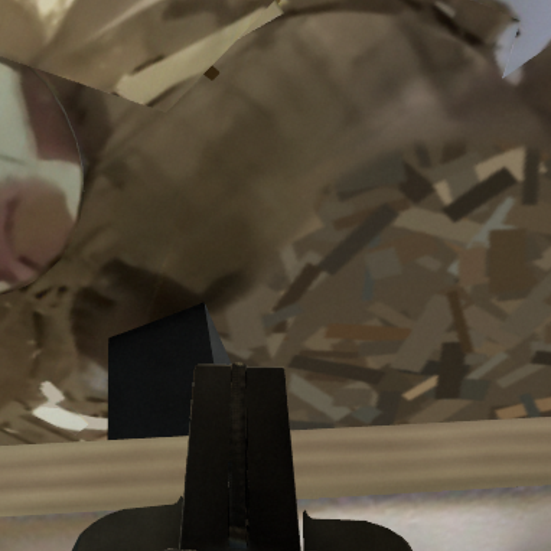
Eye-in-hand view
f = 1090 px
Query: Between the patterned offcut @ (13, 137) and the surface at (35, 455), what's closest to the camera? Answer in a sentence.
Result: From the camera's viewpoint, the closer of the patterned offcut @ (13, 137) and the surface at (35, 455) is the surface at (35, 455).
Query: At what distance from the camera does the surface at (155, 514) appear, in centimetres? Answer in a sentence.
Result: The range from the camera to the surface at (155, 514) is 11 cm.
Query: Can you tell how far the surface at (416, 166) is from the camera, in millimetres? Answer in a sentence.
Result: The camera is separated from the surface at (416, 166) by 1139 mm.
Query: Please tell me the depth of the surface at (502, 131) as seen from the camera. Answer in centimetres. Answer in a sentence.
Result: In this image, the depth of the surface at (502, 131) is roughly 112 cm.
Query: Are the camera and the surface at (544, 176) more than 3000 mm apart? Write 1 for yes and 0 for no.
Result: 0
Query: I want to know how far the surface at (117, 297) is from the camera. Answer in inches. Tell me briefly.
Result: The surface at (117, 297) is at a depth of 46 in.
